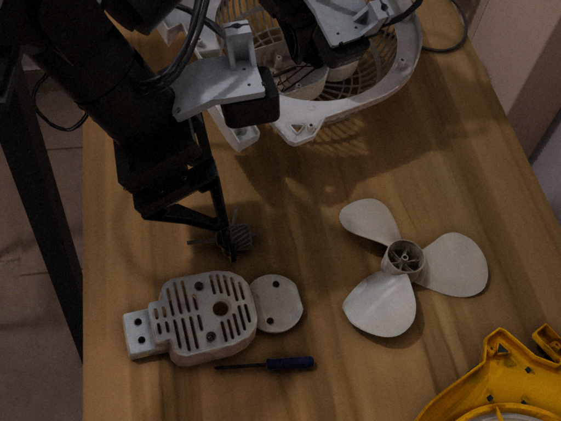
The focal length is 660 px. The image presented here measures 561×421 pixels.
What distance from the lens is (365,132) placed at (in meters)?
0.739

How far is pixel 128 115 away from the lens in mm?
464

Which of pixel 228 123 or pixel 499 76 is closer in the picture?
pixel 228 123

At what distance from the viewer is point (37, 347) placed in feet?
4.952

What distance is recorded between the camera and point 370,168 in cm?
70.9

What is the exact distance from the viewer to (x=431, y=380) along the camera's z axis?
576 mm

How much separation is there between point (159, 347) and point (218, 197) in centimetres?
13.7

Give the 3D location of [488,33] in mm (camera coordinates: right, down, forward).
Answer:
(301, -257, 957)

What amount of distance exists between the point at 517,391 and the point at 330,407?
0.161 m

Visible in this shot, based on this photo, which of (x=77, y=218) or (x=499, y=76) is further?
(x=77, y=218)

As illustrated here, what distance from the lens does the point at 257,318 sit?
0.582 meters

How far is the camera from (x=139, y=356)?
555 mm

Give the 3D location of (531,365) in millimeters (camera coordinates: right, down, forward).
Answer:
(218, 134, 574)

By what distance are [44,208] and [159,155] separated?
59.2 cm

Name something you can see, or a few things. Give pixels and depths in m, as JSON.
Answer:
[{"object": "white motor cover", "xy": [256, 300], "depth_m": 0.590}, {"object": "blue screwdriver", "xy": [277, 364], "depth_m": 0.561}, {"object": "grey power cord", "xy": [461, 12], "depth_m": 0.875}, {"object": "white fan housing", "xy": [296, 93], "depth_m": 0.729}, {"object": "rotor", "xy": [232, 241], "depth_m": 0.614}, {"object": "white fan blade", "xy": [448, 274], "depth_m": 0.632}]

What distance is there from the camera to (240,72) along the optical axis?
0.491m

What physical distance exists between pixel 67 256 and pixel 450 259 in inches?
27.96

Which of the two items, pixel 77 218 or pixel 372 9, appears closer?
pixel 372 9
